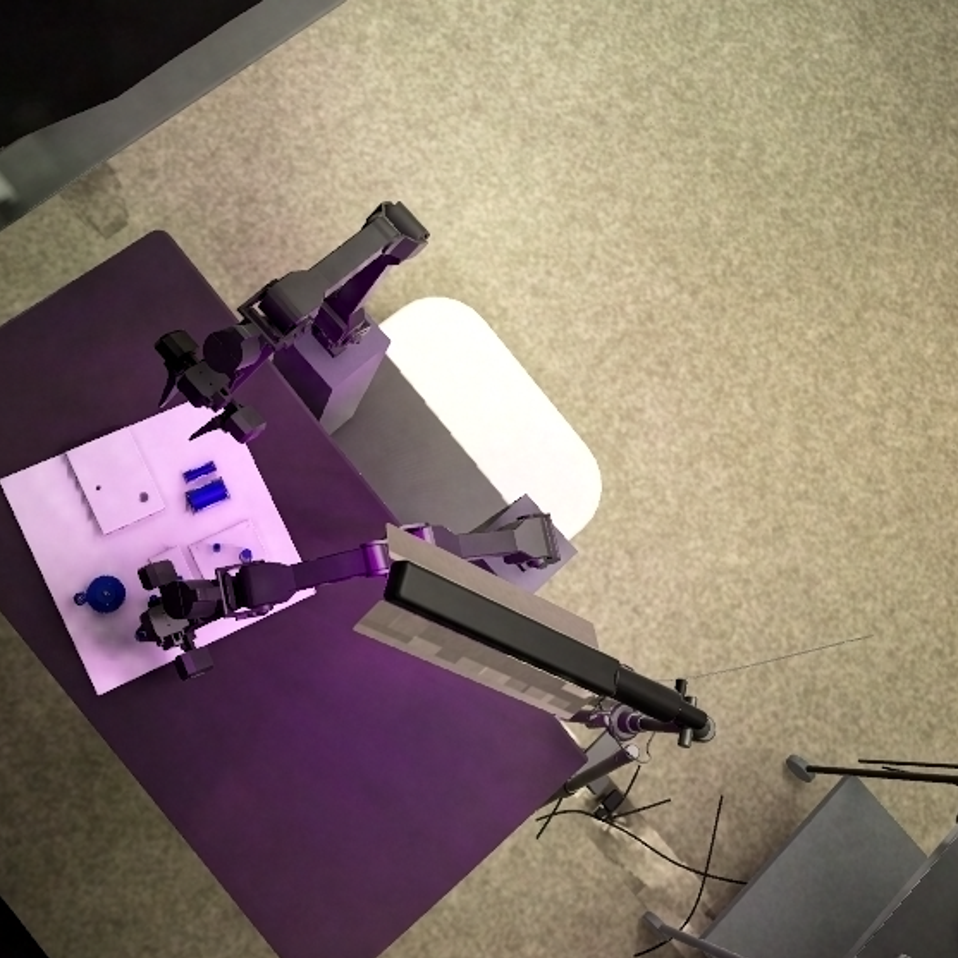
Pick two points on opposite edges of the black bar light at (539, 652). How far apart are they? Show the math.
Physical span ≈ 13.6 cm
Opposite edges: (517, 699), (561, 607)
Apparent span = √((561 - 517)² + (699 - 607)²) = 102 px
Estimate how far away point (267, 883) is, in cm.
198.5
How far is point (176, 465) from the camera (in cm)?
206.5
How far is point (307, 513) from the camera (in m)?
2.105
